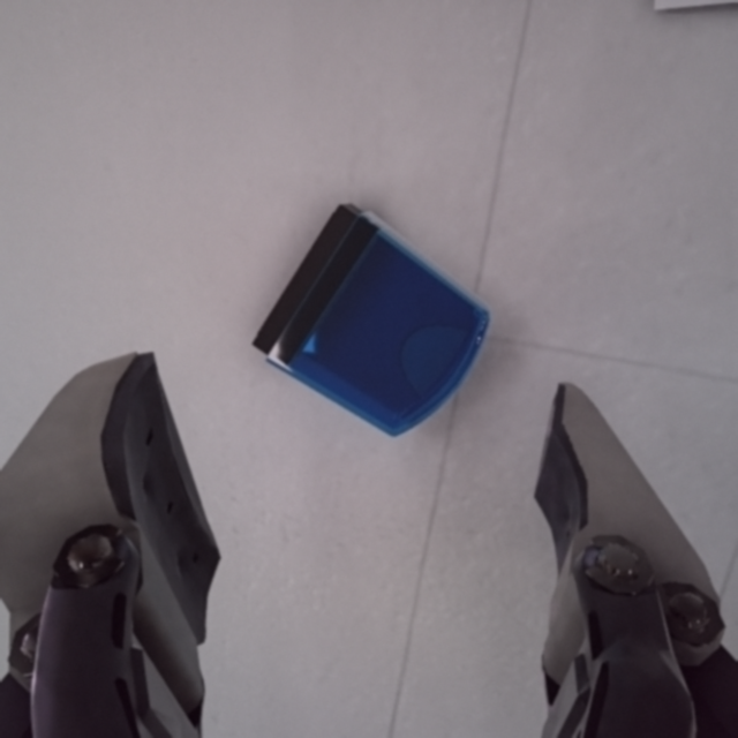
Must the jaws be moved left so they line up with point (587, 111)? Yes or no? No.
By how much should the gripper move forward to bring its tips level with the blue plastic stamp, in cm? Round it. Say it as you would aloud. Three centimetres.
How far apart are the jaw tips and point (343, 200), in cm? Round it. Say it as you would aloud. Seven centimetres.
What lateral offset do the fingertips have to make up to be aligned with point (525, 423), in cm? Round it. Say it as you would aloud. Right: five centimetres.
